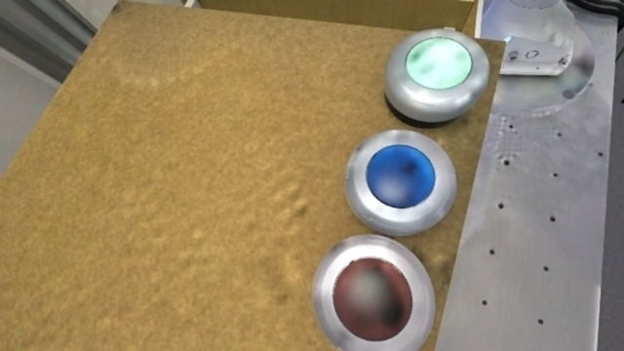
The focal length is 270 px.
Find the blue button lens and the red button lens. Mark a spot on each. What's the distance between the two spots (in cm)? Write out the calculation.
Blue button lens: at (395, 183), depth: about 17.1 cm
Red button lens: at (360, 292), depth: about 15.5 cm
Difference across the image: about 6.7 cm
Depth difference = 17.1 - 15.5 = 1.6 cm
Straight-line distance = sqrt(difference across the image^2 + depth difference^2) = sqrt(6.7^2 + 1.6^2) = 6.9 cm
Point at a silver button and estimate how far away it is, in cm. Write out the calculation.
Pixel: (372, 215)
Opposite edges: (346, 195), (454, 168)
Apparent size = sqrt((454 - 346)^2 + (195 - 168)^2) = 111 px
True size: about 7.0 cm
Distance from the camera = focal length * true size / apparent size = 270 * 7.0 / 111 = 17.0 cm
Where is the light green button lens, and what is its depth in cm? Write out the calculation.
Pixel: (428, 70)
Opposite edges: (405, 63), (470, 63)
Apparent size = 470 - 405 = 65 px
True size: about 4.4 cm
Distance from the camera = focal length * true size / apparent size = 270 * 4.4 / 65 = 18.3 cm
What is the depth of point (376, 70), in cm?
24.4
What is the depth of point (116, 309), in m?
0.216
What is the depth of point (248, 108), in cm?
25.5
